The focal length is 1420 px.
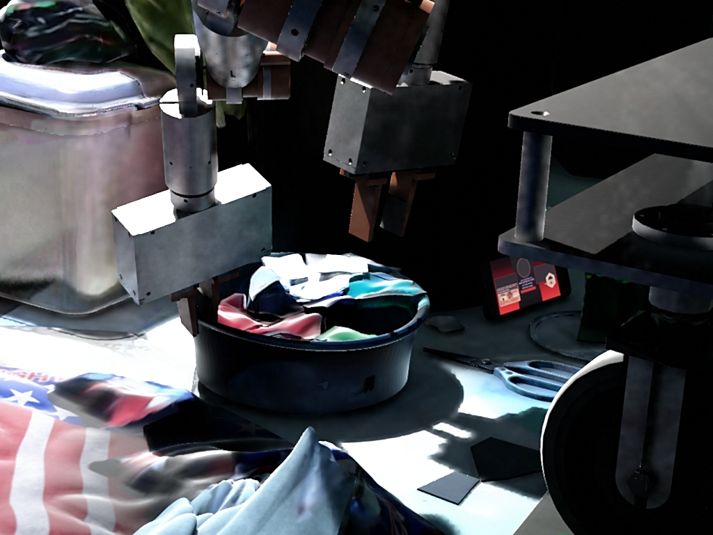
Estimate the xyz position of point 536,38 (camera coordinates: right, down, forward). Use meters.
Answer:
(0.206, -0.262, 1.620)

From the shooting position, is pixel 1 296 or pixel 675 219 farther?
pixel 1 296

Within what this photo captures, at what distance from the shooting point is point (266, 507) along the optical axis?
1.075 m

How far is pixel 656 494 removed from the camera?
1.066 metres

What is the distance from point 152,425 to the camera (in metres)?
1.336

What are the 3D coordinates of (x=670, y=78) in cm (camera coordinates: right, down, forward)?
(25.2, -15.2, 113.7)

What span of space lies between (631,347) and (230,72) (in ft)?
1.255

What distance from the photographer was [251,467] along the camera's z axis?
1216 mm

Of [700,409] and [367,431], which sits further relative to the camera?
[367,431]

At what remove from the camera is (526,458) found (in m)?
1.318

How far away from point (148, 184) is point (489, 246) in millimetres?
407

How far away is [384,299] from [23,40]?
1.684 ft

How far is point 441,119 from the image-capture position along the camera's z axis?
1.356 metres

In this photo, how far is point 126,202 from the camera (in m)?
1.621

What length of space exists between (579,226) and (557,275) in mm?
708

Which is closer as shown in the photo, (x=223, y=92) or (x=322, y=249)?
(x=223, y=92)

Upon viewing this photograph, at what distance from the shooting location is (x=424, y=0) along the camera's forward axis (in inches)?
35.67
